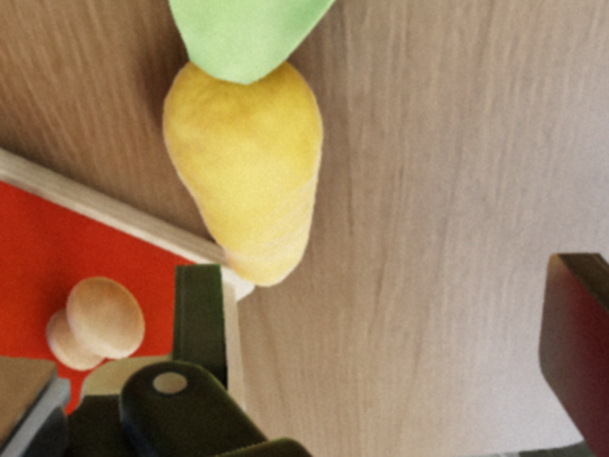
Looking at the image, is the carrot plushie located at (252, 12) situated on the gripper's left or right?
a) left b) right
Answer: a
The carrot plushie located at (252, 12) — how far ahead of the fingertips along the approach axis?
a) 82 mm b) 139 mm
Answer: a
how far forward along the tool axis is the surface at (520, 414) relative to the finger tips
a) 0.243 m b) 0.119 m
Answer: a
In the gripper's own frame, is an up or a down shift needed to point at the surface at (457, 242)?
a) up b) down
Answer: b
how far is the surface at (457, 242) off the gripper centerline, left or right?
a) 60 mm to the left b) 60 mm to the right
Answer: b
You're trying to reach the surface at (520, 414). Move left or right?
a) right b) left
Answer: a
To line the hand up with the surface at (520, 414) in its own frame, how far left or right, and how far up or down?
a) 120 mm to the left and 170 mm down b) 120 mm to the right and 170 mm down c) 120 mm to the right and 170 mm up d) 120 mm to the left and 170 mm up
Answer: b
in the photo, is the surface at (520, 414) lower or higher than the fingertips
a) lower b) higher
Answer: a
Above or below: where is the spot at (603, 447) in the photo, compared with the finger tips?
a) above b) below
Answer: b
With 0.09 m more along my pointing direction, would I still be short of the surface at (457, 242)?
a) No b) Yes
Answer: b
